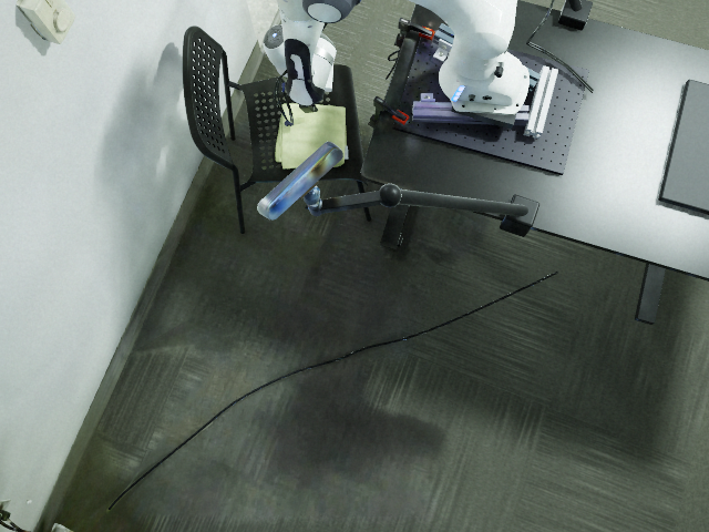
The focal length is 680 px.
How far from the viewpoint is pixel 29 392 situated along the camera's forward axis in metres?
1.814

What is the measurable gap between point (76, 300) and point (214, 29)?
935 mm

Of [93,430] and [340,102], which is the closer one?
[340,102]

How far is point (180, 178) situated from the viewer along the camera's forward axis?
2.303 metres

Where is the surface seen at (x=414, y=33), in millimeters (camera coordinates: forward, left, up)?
(1837, -162, 624)

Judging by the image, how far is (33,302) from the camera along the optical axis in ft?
5.499

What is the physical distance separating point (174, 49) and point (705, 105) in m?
1.431

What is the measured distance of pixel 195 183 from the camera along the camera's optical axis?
2448mm

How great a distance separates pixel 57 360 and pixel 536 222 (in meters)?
1.352

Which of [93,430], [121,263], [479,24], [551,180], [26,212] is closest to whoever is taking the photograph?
[479,24]

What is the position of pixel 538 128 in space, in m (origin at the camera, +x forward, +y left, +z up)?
(1.716, -0.463, 0.346)

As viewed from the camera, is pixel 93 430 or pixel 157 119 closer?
pixel 157 119

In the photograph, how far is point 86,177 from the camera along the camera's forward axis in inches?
67.45

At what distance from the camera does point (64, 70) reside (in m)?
1.467

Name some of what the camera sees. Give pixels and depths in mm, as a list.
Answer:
- black chair [193,31]: 1812 mm
- beige thermostat [43,28]: 1308 mm

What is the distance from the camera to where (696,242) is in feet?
5.572

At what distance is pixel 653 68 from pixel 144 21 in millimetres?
1320

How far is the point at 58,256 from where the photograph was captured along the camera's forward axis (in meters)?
1.712
